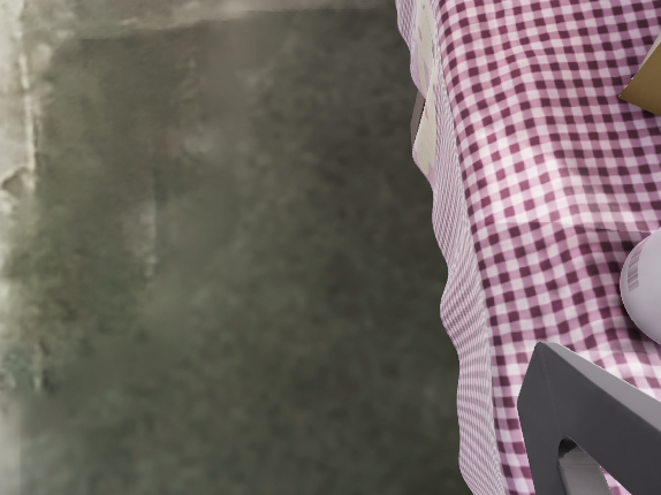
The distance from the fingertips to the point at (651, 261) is 20.5 cm.
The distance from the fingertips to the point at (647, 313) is 21.5 cm.
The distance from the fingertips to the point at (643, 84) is 26.1 cm.
